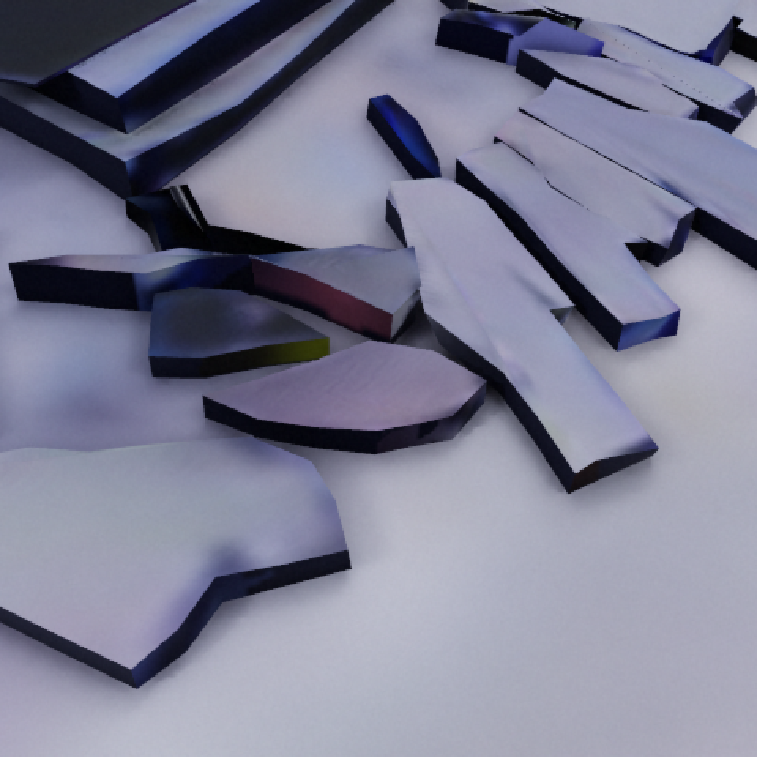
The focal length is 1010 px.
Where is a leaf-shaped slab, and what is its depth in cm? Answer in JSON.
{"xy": [350, 417], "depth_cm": 61.3}
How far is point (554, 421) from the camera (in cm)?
62.3
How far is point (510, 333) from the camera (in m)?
0.67
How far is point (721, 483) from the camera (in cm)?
63.9
